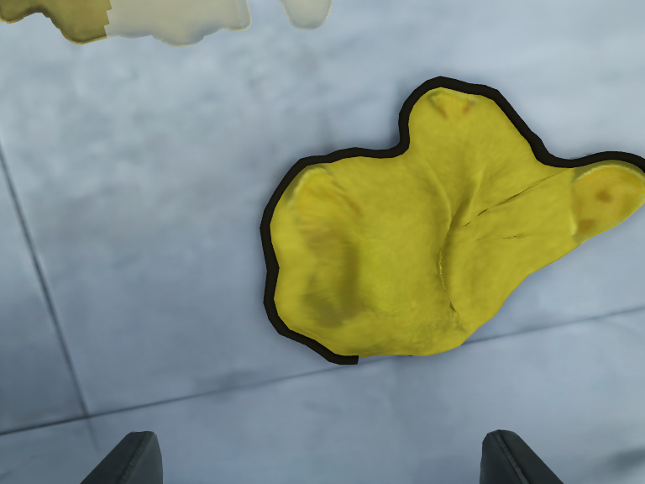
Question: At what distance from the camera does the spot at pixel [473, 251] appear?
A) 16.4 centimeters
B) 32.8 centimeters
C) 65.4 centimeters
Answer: B) 32.8 centimeters

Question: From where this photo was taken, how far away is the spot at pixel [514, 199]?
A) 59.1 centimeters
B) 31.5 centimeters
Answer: B) 31.5 centimeters

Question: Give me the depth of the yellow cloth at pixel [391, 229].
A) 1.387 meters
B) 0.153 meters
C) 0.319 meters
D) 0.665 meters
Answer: C) 0.319 meters

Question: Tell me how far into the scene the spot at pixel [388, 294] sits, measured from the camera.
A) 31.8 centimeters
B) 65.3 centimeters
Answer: A) 31.8 centimeters

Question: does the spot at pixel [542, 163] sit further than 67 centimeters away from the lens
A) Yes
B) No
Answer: B) No

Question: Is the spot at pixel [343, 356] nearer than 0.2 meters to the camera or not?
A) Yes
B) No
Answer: B) No

